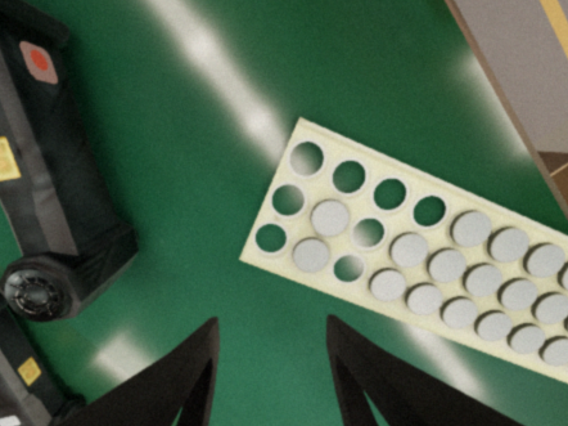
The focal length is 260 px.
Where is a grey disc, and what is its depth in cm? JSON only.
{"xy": [311, 256], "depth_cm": 18.8}
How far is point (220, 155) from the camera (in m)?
0.176
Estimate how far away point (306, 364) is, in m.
0.221
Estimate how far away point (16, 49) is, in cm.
11.8
